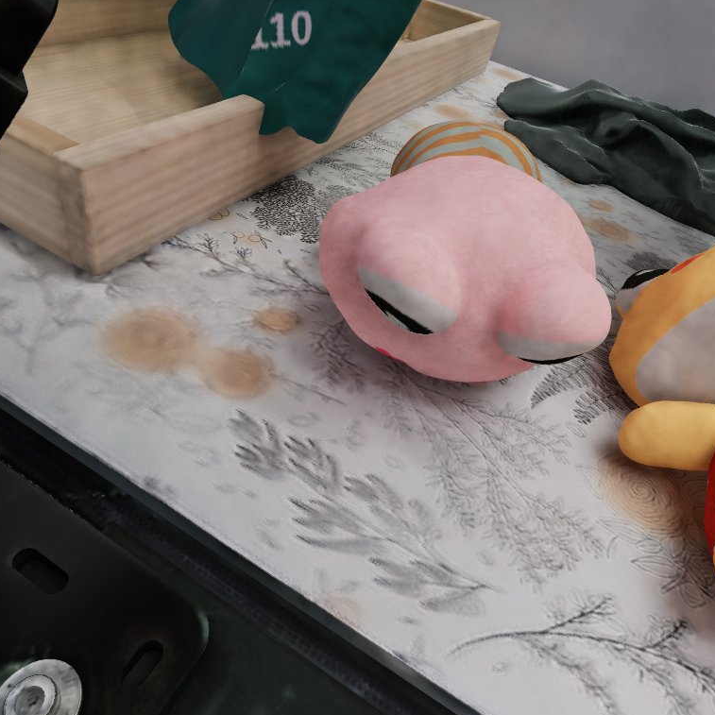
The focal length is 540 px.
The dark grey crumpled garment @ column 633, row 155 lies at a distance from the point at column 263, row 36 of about 0.332 meters.
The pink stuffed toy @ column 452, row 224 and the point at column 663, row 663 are 0.158 meters apart.
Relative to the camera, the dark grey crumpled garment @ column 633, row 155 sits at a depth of 0.457 meters.
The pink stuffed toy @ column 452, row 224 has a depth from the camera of 0.182 meters.
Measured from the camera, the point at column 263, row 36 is 0.286 meters away.
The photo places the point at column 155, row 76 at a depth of 0.401 meters.
